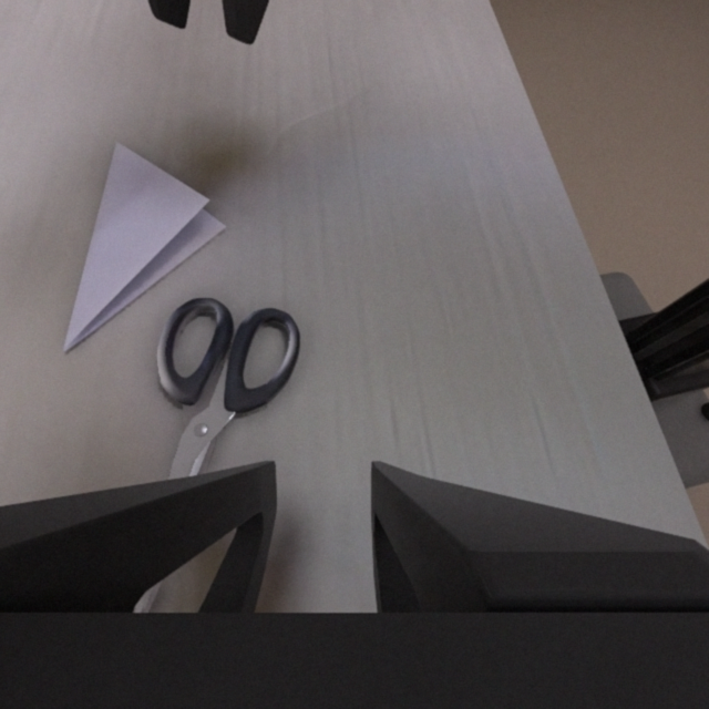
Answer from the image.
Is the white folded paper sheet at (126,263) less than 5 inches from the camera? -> No.
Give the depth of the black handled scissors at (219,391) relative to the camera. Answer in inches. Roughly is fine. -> 6 inches.
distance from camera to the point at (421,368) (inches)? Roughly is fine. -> 7 inches.
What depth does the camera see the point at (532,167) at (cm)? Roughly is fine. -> 23 centimeters.
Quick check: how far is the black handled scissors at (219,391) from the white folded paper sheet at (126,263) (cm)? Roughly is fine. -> 8 centimeters.
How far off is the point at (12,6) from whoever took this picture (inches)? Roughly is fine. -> 12 inches.
